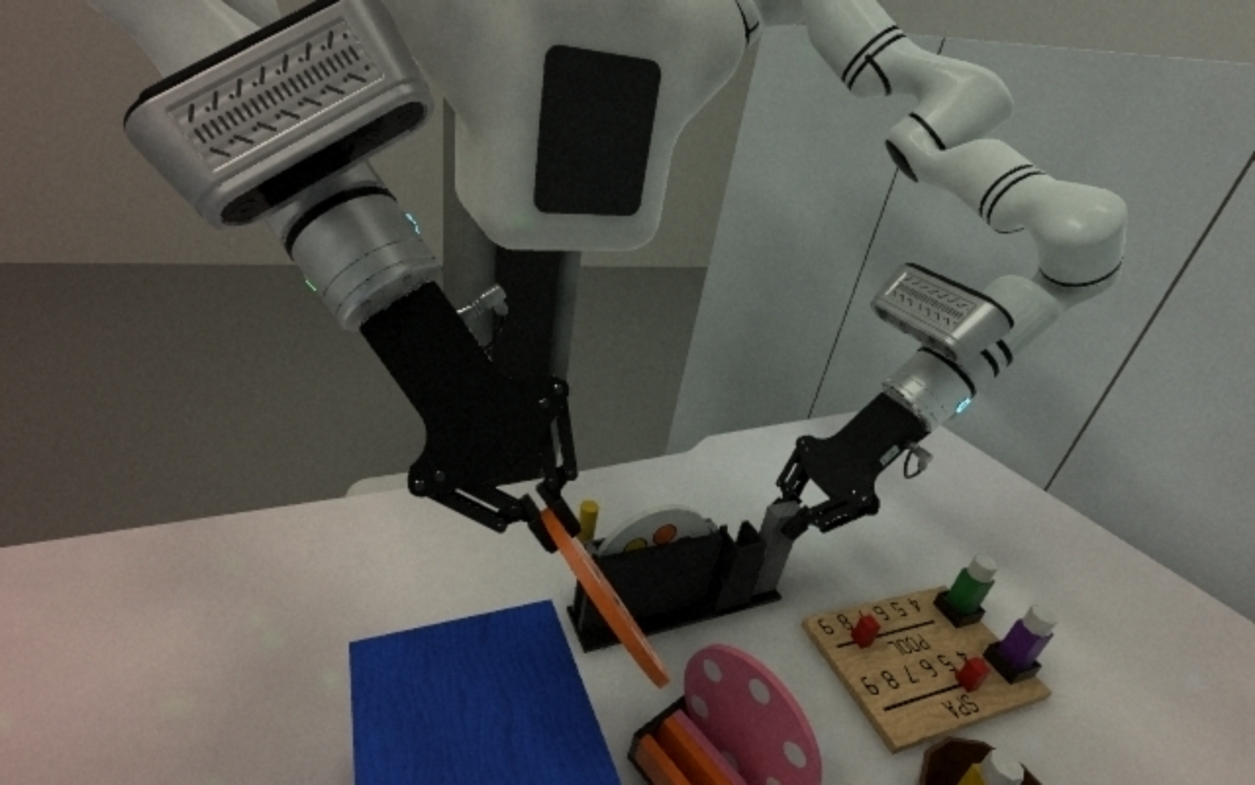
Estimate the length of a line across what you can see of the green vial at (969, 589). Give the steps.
Real span: about 5.7 cm
Opposite edges: (956, 609), (990, 557)
Span in pixels = sqrt((990 - 956)^2 + (609 - 557)^2) = 62 px
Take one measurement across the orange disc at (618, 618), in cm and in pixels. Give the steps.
Real span: about 9.7 cm
Opposite edges: (545, 508), (663, 686)
Span in pixels = sqrt((663 - 545)^2 + (686 - 508)^2) = 214 px
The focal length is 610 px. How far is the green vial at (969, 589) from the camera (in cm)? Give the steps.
Distance = focal length * real span / span in pixels = 610 * 5.7 / 62 = 56.1 cm
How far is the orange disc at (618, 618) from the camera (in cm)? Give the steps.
Distance = focal length * real span / span in pixels = 610 * 9.7 / 214 = 27.6 cm
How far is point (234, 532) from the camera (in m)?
0.532
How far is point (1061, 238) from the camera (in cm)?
46.5
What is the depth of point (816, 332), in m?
1.125
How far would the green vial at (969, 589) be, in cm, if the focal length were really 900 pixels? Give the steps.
Distance = focal length * real span / span in pixels = 900 * 5.7 / 62 = 82.7 cm
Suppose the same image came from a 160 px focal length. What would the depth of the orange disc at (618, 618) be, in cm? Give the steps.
Distance = focal length * real span / span in pixels = 160 * 9.7 / 214 = 7.3 cm
